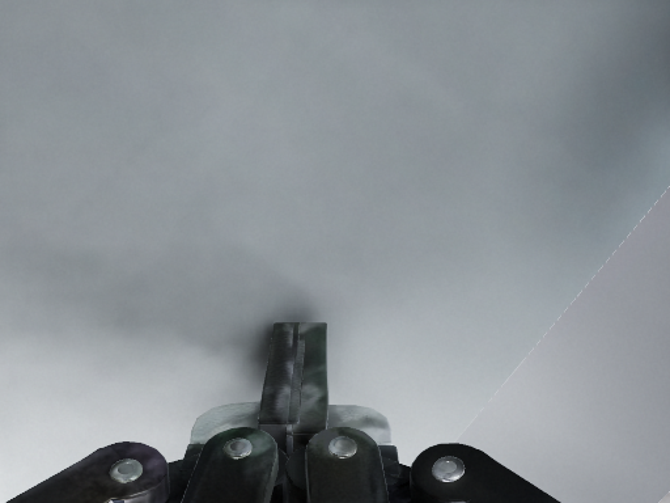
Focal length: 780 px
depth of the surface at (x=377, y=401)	7.2 in.
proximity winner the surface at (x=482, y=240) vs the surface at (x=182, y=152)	The surface at (x=182, y=152).
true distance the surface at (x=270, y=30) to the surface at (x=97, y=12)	1.2 in.
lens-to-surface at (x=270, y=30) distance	5.6 in.
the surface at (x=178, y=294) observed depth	6.2 in.
